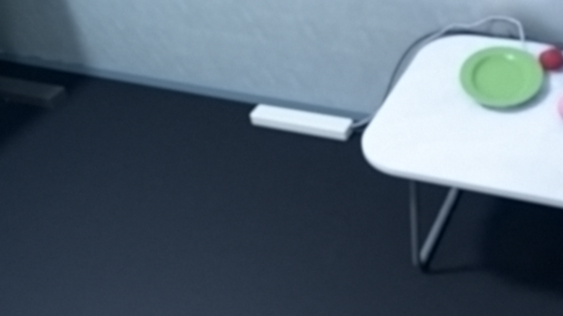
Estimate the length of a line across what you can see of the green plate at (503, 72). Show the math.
Real size ~ 16.9 cm
Edge pixels: (458, 76), (543, 76)
Size in pixels = 543 - 458 = 85 px
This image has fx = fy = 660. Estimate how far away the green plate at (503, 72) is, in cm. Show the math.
Distance = focal length * real size / size in pixels = 660 * 16.9 / 85 = 131.2 cm
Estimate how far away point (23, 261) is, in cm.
157.4
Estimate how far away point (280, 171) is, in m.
1.741
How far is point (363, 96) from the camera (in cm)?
181.6
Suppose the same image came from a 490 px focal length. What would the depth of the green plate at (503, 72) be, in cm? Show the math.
Distance = focal length * real size / size in pixels = 490 * 16.9 / 85 = 97.4 cm
